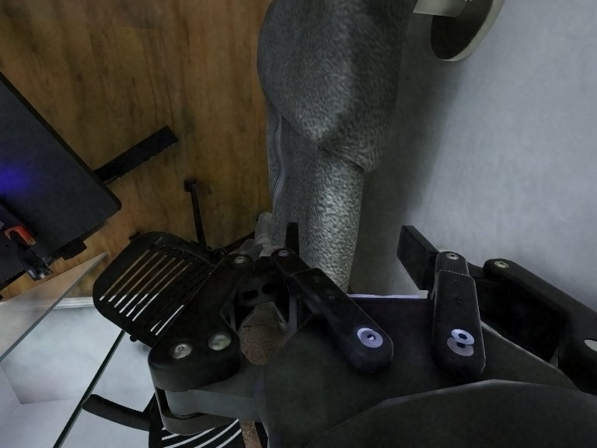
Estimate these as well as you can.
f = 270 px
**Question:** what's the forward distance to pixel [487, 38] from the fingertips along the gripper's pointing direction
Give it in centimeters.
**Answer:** Something like 2.3 cm.

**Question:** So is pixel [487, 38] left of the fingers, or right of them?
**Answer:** Right!

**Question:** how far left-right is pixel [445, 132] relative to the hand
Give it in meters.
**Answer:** For pixel [445, 132]: 0.070 m right.

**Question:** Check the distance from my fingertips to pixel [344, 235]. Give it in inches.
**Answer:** Looks like 0.6 in.

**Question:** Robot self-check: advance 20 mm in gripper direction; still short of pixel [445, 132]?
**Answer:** Yep

